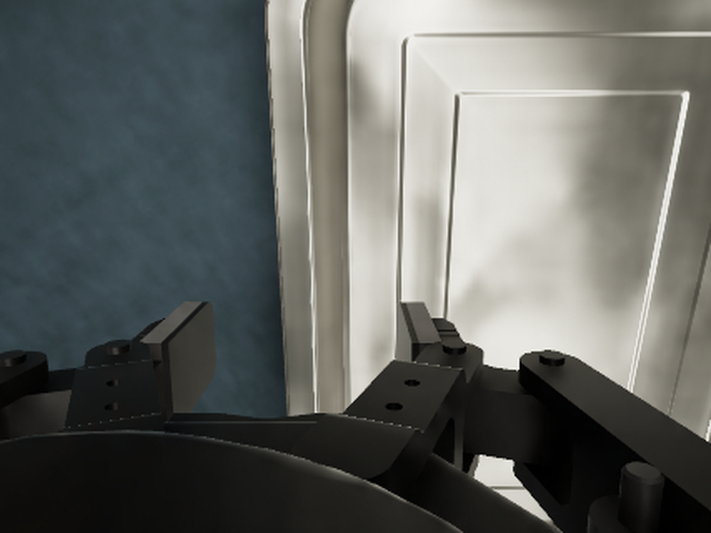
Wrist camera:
[request] Would you say the spot at [262, 135] or the spot at [497, 478] is farther from the camera? Format: JSON
[reply] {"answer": "spot at [497, 478]"}
[request] What's the depth of the spot at [24, 15] in this frame in mm? Format: JSON
[reply] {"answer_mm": 185}
[request] What depth would a depth sensor at the camera report for the spot at [287, 225] in mm? Format: JSON
[reply] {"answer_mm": 189}
[request] is the spot at [140, 368] more distant from the lens than the spot at [67, 273]
Format: JSON
[reply] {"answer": false}
